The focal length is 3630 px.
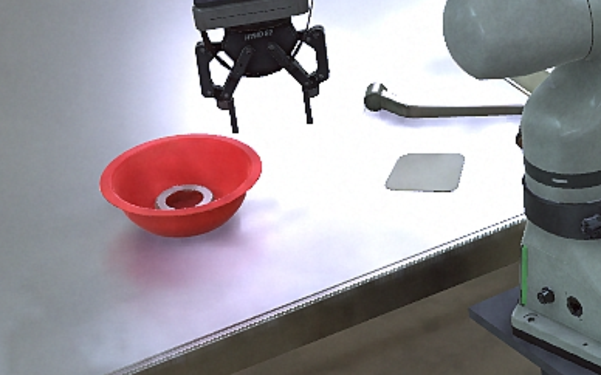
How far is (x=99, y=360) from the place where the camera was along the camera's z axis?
3748mm

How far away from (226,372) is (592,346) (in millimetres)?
398

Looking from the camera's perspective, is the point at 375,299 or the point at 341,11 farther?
the point at 341,11

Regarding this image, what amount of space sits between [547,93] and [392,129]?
0.52 meters

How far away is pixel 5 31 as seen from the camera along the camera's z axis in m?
4.43

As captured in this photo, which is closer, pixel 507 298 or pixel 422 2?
pixel 507 298

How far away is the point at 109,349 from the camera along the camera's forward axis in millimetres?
3765

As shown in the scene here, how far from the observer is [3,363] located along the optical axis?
12.348ft

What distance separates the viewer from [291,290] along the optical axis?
3827 millimetres

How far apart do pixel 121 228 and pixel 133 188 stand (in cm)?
5.5

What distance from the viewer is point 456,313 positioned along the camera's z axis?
17.249 ft

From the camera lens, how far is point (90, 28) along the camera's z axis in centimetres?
440.9

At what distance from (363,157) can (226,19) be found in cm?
28.8

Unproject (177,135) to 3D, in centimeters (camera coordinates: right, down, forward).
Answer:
(-13.7, -5.8, 403.8)

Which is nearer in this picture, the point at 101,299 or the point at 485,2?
the point at 485,2

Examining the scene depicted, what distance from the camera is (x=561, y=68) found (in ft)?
11.90

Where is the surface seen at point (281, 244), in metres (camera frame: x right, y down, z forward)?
(-0.021, 0.061, 3.913)
